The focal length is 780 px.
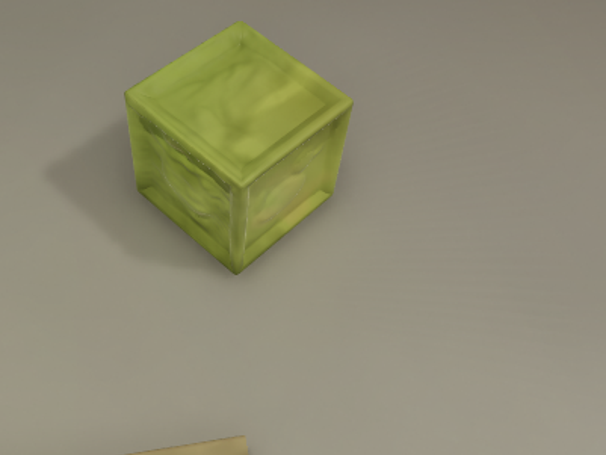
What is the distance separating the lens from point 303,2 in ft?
1.20

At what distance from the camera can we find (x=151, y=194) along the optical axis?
29.0 cm

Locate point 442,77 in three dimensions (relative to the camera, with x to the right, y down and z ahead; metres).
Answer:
(0.062, -0.067, 0.348)

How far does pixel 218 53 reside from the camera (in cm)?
27.0

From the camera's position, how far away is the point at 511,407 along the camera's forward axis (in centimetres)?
26.2

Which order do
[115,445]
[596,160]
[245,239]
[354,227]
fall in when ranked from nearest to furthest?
1. [115,445]
2. [245,239]
3. [354,227]
4. [596,160]

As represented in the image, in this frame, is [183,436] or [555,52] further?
[555,52]

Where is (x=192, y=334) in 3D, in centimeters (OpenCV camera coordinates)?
(-3.7, 3.6, 26.5)

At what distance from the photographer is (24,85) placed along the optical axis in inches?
12.60

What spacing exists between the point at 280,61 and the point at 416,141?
8.2 centimetres

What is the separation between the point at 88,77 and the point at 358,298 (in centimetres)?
14.8

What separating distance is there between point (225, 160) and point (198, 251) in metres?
0.05

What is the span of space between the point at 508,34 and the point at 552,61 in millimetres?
25

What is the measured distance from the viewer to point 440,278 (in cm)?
28.8

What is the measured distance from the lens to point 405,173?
314mm

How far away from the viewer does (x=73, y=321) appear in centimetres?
26.3

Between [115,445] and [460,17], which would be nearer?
[115,445]

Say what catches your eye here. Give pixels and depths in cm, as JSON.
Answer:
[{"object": "lime green block", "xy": [215, 159], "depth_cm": 24.1}]
